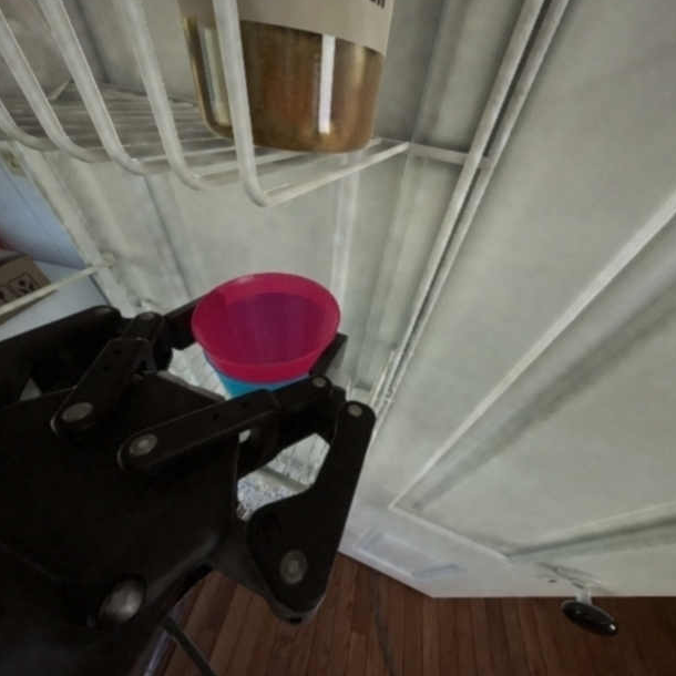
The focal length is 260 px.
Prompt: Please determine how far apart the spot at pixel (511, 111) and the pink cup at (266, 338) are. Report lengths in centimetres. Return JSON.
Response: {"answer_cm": 18.2}

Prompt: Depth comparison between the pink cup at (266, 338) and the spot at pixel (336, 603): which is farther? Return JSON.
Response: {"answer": "spot at pixel (336, 603)"}

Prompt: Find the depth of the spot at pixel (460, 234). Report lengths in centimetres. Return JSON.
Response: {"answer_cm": 13.2}

